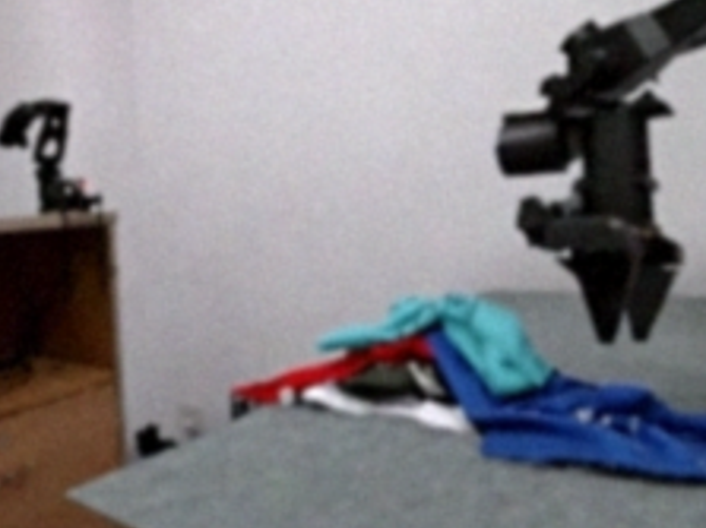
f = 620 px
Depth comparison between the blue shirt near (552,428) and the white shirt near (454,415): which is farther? the white shirt
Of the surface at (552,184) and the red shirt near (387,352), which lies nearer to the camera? the red shirt near (387,352)
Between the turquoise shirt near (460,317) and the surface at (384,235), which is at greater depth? the surface at (384,235)
